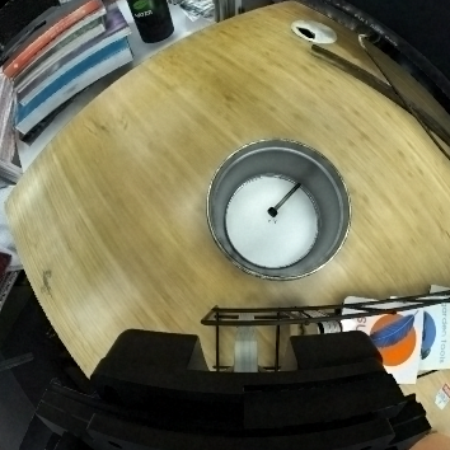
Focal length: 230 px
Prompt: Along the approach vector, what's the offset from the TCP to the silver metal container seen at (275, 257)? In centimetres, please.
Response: 10 centimetres

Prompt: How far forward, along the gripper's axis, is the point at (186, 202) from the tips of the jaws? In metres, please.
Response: 0.15 metres

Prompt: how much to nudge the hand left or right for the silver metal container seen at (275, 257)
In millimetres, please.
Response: 29 millimetres right

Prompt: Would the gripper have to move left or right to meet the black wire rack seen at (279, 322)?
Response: Right

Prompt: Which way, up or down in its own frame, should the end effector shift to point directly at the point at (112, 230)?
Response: Up

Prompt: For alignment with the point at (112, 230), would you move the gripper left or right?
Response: Left

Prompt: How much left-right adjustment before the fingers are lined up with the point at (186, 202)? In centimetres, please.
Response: 7 centimetres left

